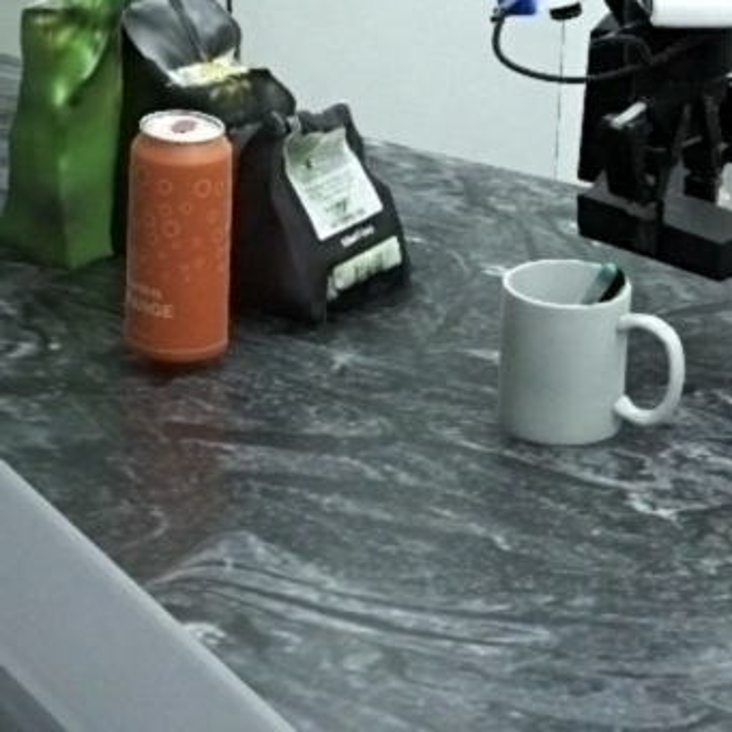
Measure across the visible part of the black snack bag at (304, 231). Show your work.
Physical span ~ 14.3 cm
Edges: (269, 113), (329, 311)
Span in the image = sqrt((329 - 269)**2 + (311 - 113)**2) = 207 px
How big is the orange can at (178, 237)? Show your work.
Physical span ~ 16.6 cm
Edges: (174, 368), (182, 111)
Span in the image = sqrt((182 - 174)**2 + (368 - 111)**2) = 257 px
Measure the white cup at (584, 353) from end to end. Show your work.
Physical span ~ 11.6 cm
Edges: (500, 350), (682, 358)
Span in the image = sqrt((682 - 500)**2 + (358 - 350)**2) = 182 px
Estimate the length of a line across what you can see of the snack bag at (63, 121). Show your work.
Physical span ~ 7.3 cm
Edges: (15, 115), (117, 128)
Span in the image = sqrt((117 - 15)**2 + (128 - 115)**2) = 103 px
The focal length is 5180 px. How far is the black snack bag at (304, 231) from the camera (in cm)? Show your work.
Depth = focal length * physical span / span in the image = 5180 * 14.3 / 207 = 357.8 cm
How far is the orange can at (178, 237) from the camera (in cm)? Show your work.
Depth = focal length * physical span / span in the image = 5180 * 16.6 / 257 = 334.6 cm
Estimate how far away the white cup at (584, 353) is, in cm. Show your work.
Depth = focal length * physical span / span in the image = 5180 * 11.6 / 182 = 330.2 cm
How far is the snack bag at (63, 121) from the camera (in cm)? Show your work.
Depth = focal length * physical span / span in the image = 5180 * 7.3 / 103 = 367.1 cm
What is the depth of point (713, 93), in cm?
346.4
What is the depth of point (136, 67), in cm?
347.2
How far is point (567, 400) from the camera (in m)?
3.258
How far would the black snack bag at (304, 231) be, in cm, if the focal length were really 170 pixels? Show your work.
Depth = focal length * physical span / span in the image = 170 * 14.3 / 207 = 11.7 cm
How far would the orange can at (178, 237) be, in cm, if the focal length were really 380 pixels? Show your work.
Depth = focal length * physical span / span in the image = 380 * 16.6 / 257 = 24.5 cm
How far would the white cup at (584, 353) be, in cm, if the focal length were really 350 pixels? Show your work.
Depth = focal length * physical span / span in the image = 350 * 11.6 / 182 = 22.3 cm
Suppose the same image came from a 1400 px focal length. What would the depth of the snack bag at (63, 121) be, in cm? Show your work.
Depth = focal length * physical span / span in the image = 1400 * 7.3 / 103 = 99.2 cm
